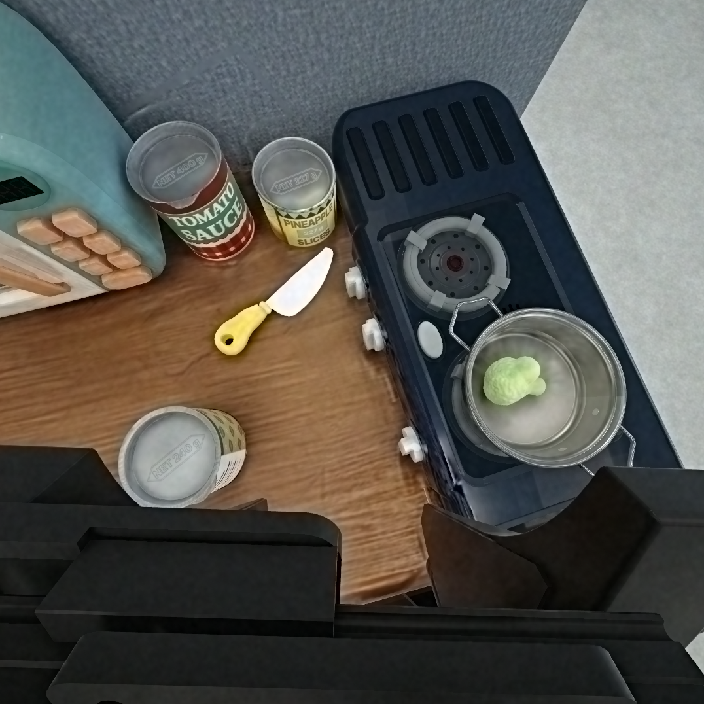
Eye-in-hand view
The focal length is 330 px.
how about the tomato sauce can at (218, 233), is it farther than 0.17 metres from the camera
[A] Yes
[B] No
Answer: [A]
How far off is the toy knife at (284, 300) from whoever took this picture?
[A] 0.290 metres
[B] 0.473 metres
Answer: [A]
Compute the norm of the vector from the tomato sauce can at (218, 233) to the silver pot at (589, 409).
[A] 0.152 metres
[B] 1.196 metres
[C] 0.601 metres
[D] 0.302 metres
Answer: [D]
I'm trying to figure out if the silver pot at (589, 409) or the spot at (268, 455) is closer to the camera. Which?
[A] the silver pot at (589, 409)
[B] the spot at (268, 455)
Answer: [A]
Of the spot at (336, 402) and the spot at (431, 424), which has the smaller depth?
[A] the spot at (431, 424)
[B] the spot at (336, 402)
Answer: [A]
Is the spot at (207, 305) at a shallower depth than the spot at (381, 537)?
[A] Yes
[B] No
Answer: [B]
